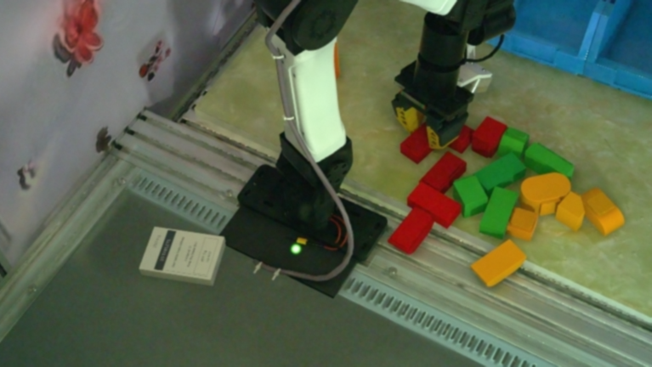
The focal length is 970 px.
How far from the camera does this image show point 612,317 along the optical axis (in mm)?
1202

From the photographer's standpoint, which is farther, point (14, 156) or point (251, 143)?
point (251, 143)

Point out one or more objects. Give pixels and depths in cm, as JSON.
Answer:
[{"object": "white box", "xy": [167, 245], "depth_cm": 126.8}, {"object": "long orange toy brick", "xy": [507, 261], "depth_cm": 121.2}, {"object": "small red toy brick", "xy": [483, 142], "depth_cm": 131.1}, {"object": "orange rounded toy brick", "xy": [540, 195], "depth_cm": 125.2}, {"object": "long red toy brick", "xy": [415, 140], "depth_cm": 132.8}]

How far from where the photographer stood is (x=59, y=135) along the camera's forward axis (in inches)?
50.39

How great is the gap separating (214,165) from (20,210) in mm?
267

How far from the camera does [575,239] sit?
124.8 centimetres

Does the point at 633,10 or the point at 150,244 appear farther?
the point at 633,10

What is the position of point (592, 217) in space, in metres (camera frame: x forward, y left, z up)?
(1.253, -0.343, -0.044)

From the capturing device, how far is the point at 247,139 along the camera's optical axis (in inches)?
55.37

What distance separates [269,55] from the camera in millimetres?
1473

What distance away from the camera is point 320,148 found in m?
1.14

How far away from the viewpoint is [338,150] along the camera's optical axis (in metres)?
1.17

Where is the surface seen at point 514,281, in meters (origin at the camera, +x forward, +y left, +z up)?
(1.222, -0.237, -0.123)

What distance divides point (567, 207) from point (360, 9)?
481 millimetres

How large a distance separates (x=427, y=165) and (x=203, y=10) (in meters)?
0.42

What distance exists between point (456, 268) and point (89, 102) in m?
0.54

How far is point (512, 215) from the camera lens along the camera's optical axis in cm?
125.3

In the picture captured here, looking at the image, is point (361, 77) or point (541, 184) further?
point (361, 77)
